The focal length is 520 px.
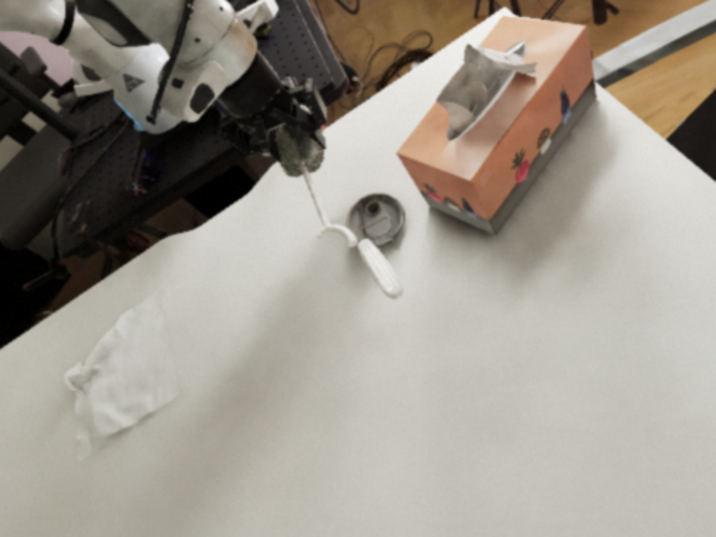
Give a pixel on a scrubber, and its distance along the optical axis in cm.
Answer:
(293,158), 69.0 cm

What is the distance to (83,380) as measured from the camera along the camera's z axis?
887mm

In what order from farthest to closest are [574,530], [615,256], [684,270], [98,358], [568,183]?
[98,358]
[568,183]
[615,256]
[684,270]
[574,530]

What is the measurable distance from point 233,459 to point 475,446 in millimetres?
321

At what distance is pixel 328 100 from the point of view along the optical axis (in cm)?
95.4

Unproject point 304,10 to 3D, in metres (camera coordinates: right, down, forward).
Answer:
(-0.116, -0.562, 1.114)

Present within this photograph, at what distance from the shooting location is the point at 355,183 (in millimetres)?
827

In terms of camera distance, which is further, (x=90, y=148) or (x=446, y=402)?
(x=90, y=148)

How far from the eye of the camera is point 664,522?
0.48 metres

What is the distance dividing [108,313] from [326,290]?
463 millimetres

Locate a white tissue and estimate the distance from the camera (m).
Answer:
(479, 57), 0.576 m

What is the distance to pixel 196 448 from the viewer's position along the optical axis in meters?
0.73

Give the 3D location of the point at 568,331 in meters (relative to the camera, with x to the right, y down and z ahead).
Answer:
(0.229, 0.068, 0.588)

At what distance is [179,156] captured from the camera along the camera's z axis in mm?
1031

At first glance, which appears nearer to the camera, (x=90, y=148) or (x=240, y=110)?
(x=240, y=110)

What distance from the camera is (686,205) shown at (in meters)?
0.59

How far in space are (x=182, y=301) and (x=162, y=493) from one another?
0.30m

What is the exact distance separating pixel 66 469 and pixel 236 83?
2.190 ft

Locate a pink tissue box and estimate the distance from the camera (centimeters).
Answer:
[506, 148], 60.2 centimeters

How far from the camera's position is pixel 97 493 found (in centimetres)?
77.7
